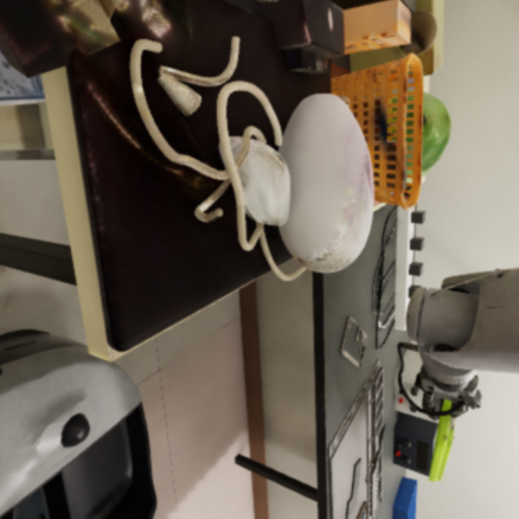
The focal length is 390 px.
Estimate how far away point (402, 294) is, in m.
0.95
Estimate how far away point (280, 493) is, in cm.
175.0
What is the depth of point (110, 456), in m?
0.83
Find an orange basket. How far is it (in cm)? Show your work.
Position in the image: (384, 91)
Edge pixels: (373, 67), (417, 203)
Span in pixels = sqrt((417 - 373)^2 + (203 - 67)^2) = 143 px
Real span ≈ 16.6 cm
Distance = focal length * real span / span in pixels = 390 * 16.6 / 143 = 45.3 cm
